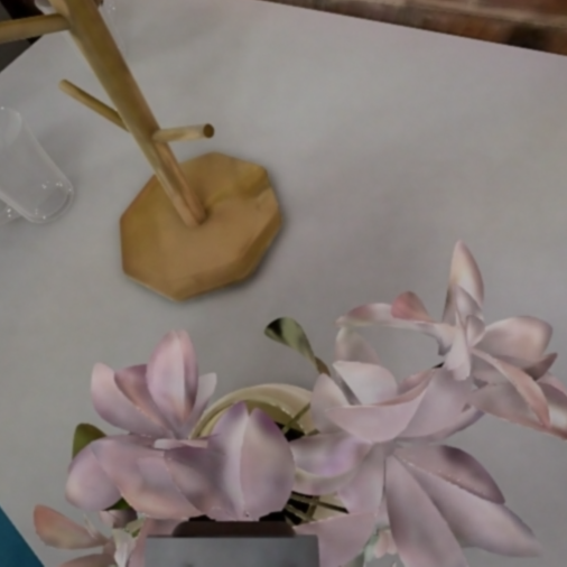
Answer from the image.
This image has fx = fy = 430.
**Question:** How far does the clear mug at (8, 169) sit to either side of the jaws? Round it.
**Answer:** Best guess: 0.21 m left.

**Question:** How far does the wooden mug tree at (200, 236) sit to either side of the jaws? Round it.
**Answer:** Best guess: 0.04 m left.

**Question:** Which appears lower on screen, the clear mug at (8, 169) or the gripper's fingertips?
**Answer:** In the image, the gripper's fingertips appear lower than the clear mug at (8, 169).

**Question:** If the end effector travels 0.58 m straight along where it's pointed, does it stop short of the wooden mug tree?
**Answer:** No.

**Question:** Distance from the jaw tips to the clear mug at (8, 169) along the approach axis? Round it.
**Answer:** Estimated 0.25 m.

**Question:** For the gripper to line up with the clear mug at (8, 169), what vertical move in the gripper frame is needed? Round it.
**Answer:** A correction of 0.15 m up.

